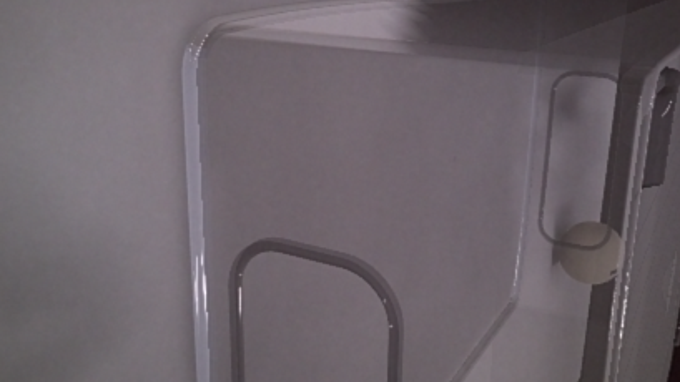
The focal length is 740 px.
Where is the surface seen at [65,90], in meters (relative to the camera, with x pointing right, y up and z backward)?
(-0.041, 0.015, -0.108)

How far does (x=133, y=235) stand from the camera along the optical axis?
0.412 ft

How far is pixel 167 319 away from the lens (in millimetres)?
137

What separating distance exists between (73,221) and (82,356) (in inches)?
0.90

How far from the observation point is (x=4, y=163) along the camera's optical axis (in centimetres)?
10.0

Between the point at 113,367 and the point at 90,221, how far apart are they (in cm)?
2.7

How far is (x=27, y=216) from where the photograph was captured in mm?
105

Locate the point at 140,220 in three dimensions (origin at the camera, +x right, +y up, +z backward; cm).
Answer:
(-3.4, -0.5, -12.6)

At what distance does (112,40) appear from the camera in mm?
114

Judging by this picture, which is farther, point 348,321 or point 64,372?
point 348,321

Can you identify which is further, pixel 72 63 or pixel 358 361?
pixel 358 361

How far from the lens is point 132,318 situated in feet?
0.42

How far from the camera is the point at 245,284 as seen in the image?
0.16 meters

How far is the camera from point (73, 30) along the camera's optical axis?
0.11 m

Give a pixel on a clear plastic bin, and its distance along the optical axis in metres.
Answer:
(507,108), 0.102 metres

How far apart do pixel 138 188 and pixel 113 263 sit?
0.52 inches

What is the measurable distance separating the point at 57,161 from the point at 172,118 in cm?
2.6
